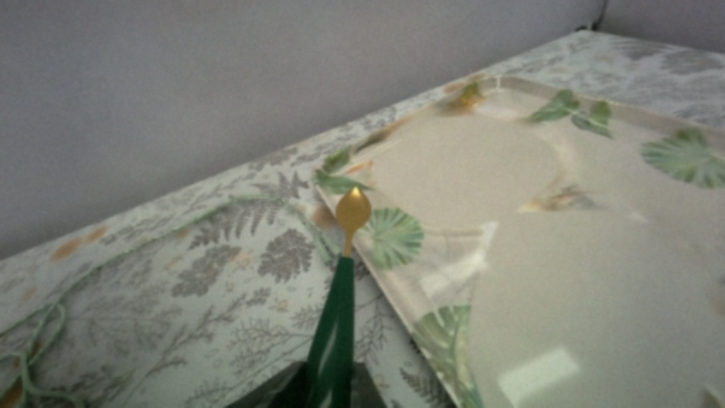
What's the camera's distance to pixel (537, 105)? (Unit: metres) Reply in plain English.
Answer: Pixel (537, 105) lies at roughly 0.32 m from the camera.
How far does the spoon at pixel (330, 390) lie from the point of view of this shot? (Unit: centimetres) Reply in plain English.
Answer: The camera sees the spoon at pixel (330, 390) at a depth of 9 cm.
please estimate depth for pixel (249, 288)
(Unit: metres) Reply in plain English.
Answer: Seen from the camera, pixel (249, 288) lies at a depth of 0.25 m.
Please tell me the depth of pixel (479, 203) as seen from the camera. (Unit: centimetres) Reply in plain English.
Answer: Along the camera's viewing axis, pixel (479, 203) is 24 cm out.
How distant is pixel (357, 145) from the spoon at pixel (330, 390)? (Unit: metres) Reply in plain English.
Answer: Straight-line distance, the spoon at pixel (330, 390) to pixel (357, 145): 0.28 m.
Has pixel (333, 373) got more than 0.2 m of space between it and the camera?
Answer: No.
